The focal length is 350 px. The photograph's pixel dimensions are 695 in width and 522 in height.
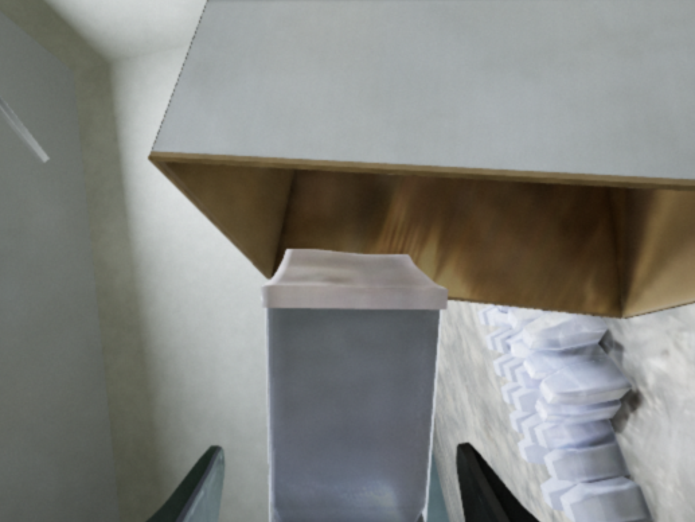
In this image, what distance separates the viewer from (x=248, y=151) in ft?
0.555

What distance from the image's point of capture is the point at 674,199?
0.326 meters

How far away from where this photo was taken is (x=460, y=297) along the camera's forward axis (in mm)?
403

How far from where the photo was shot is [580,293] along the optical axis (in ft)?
1.285

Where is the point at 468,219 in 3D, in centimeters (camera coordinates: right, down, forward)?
(14.7, -5.0, 43.2)

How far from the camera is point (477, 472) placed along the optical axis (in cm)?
11.7

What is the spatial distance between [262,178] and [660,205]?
0.385 meters

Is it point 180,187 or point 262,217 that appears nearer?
point 180,187

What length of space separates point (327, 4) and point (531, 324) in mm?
603

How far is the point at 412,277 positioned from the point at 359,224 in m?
0.340

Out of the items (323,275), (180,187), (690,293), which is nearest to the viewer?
(323,275)

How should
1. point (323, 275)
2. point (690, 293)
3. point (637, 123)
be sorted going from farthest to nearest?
point (690, 293) > point (637, 123) > point (323, 275)

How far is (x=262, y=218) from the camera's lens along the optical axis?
367 millimetres

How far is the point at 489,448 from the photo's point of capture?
4.714 feet

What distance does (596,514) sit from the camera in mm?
597

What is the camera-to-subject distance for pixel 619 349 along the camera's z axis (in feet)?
1.907

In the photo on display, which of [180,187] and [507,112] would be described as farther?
[180,187]

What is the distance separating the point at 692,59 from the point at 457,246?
27.0 centimetres

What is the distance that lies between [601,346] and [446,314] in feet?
3.416

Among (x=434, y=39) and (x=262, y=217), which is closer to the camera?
(x=434, y=39)

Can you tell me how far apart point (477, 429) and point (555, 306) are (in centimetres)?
139.9

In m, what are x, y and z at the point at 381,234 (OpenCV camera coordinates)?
(0.041, -0.033, 0.437)

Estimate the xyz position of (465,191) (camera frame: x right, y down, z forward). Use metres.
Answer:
(0.148, -0.087, 0.445)
